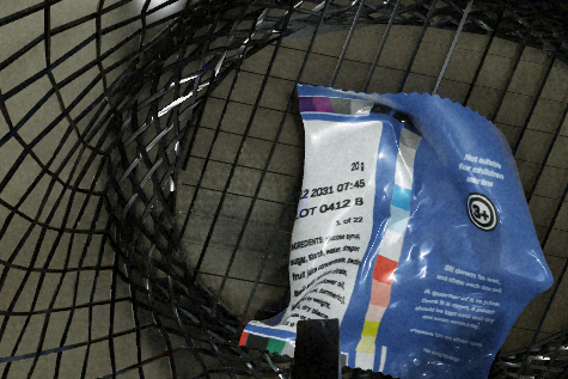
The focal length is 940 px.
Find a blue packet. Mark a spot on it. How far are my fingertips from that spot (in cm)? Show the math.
Where the fingertips would meet: pixel (528, 354), depth ~ 16.7 cm
Blue packet: pixel (383, 171), depth ~ 23.9 cm
Ahead = object depth - fingertip depth = 23.9 - 16.7 = 7.2 cm
Right of the fingertips ~ -2.3 cm
Down from the fingertips ~ -2.8 cm
Straight-line distance = sqrt(ahead**2 + right**2 + down**2) = sqrt(7.2**2 + (-2.3)**2 + (-2.8)**2) = 8.1 cm
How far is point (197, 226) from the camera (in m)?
0.25
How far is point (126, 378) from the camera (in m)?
0.26
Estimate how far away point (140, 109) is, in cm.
24.2
